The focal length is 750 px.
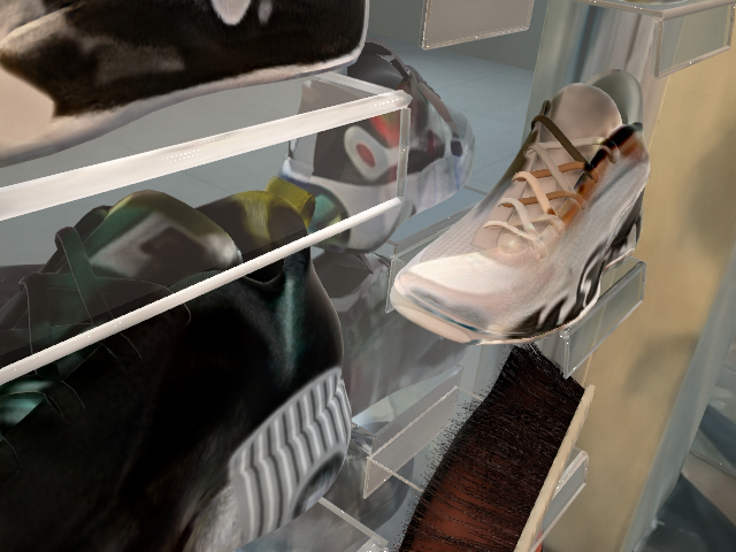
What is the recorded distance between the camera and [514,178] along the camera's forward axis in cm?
44.0

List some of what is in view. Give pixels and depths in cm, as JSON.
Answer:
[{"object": "brush", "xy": [489, 457], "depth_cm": 50.1}]

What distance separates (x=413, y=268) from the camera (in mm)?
390

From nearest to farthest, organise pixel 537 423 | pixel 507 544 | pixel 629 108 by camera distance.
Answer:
pixel 507 544
pixel 629 108
pixel 537 423

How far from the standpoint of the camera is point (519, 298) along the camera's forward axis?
1.273ft

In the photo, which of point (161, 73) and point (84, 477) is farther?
point (84, 477)

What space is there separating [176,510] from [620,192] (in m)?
0.328

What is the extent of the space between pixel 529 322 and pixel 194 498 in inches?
8.84

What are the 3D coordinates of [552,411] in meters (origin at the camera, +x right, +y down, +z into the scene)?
(0.138, 0.101, 0.560)

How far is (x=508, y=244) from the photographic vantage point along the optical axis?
0.410m

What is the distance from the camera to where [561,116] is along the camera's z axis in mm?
455

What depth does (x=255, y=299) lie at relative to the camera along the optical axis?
0.723 feet

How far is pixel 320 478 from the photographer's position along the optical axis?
0.260 metres

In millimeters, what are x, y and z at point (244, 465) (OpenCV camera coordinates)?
(-39, 59, 233)

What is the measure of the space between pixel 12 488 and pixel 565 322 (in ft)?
0.985

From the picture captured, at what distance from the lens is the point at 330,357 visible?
26.4 cm

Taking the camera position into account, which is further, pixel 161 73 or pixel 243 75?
pixel 243 75

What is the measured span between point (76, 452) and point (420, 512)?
30.1 cm
